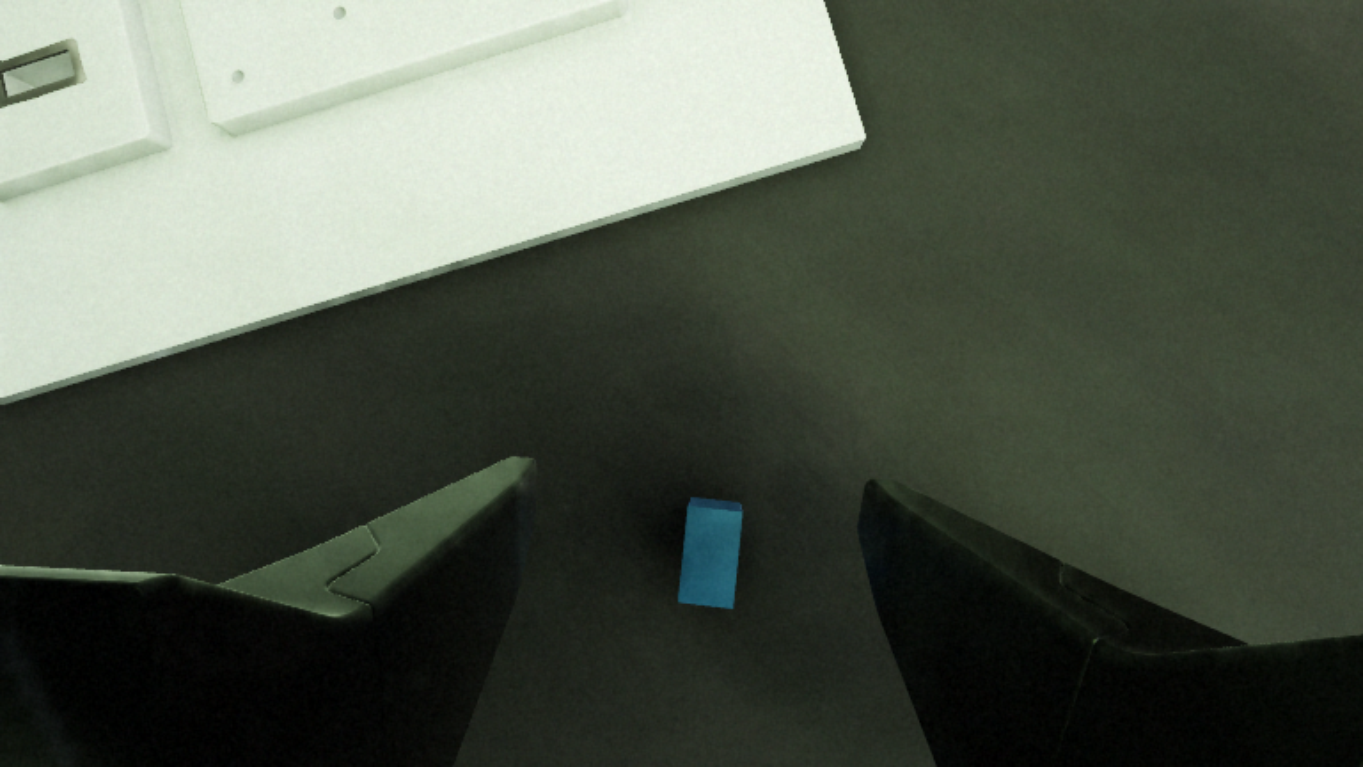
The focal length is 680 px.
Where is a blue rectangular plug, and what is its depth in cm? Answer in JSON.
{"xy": [710, 535], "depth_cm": 14.6}
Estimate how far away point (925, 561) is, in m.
0.088
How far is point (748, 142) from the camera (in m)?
0.171
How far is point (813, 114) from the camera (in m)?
0.170
